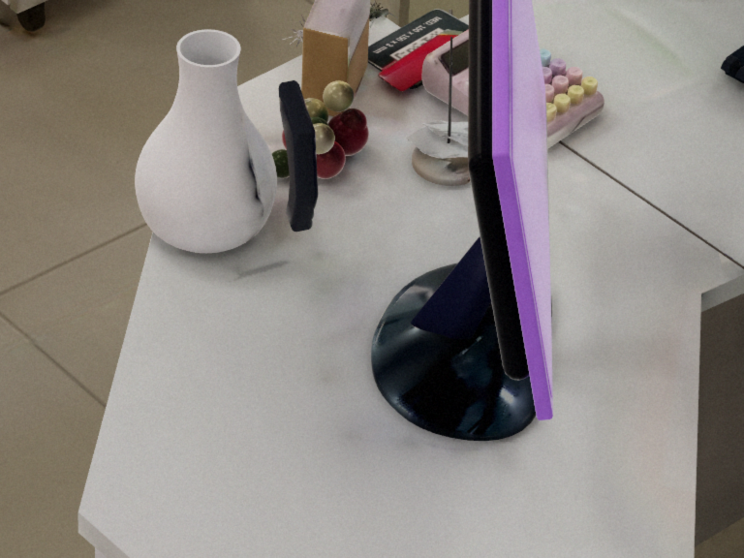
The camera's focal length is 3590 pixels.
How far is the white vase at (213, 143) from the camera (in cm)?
332.9
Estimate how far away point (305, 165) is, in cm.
326.9
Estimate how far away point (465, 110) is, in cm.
350.0
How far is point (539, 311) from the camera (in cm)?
296.5
